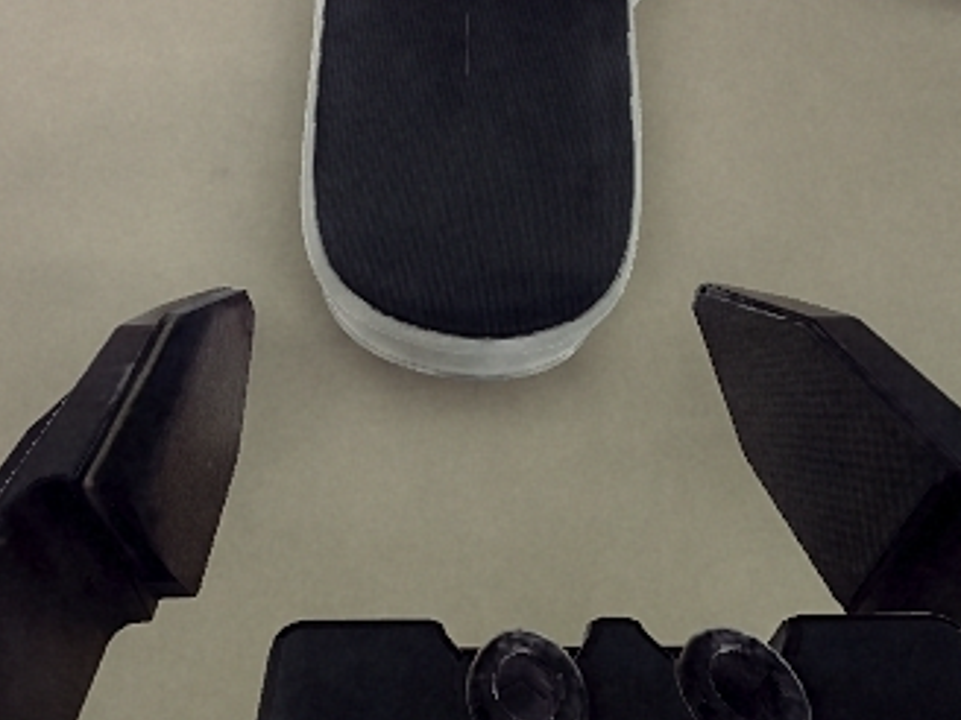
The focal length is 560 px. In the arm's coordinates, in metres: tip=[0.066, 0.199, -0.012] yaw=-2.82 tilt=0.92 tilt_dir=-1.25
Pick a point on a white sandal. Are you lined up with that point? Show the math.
White sandal: at (446, 86)
Going straight down, the gripper lands at: (456, 319)
Offset right in the image ~ 0.000 m
Offset up in the image ~ 0.061 m
Image right, in the arm's axes = (cos(yaw), sin(yaw)) = (cos(-2.82), sin(-2.82)) = (-0.949, -0.316)
Image up, in the arm's axes = (-sin(yaw), cos(yaw)) = (0.316, -0.949)
Move = offset right * image right + offset up * image up = 0.000 * (-0.949, -0.316) + 0.061 * (0.316, -0.949) = (0.019, -0.058) m
New position = tip + move = (0.066, 0.199) + (0.019, -0.058) = (0.085, 0.141) m
Length of the move = sqrt(0.019**2 + (-0.058)**2) = 0.061 m
Lined up (within 0.02 m)? 0.061 >= 0.02, so no
